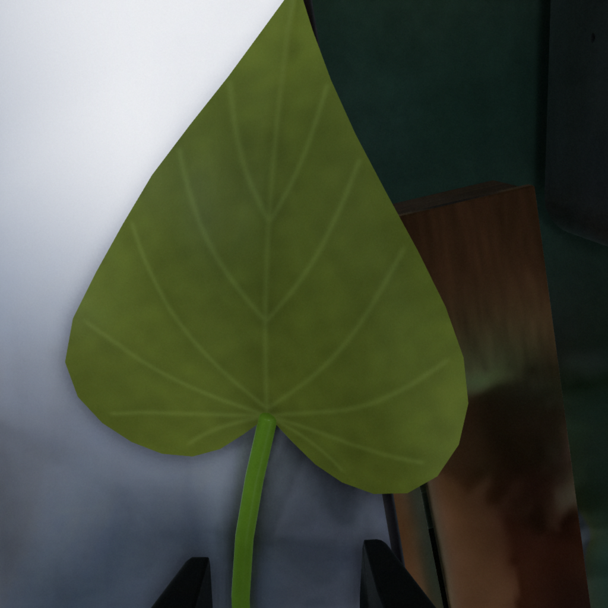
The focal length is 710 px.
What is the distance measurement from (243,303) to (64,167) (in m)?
0.03

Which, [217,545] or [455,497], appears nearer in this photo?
[217,545]

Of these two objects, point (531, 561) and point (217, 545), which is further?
point (531, 561)

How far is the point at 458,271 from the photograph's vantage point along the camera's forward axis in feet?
2.52

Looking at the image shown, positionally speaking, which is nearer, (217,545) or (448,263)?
(217,545)

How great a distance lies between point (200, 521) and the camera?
0.12 m

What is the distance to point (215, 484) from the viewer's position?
115 mm

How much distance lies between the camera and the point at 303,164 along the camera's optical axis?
3.63 inches

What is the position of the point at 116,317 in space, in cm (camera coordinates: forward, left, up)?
(10.1, 2.7, -0.2)

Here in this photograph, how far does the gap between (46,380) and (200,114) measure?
4.8 cm

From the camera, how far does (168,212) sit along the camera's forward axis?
0.310ft

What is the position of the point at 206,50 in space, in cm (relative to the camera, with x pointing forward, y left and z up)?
(9.9, 1.4, 3.5)

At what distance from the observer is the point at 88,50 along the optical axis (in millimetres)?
98

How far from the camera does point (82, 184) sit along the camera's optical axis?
0.10 m

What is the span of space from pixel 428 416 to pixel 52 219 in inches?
2.38

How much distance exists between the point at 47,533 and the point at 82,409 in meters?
0.02

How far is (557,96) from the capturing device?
2.547ft
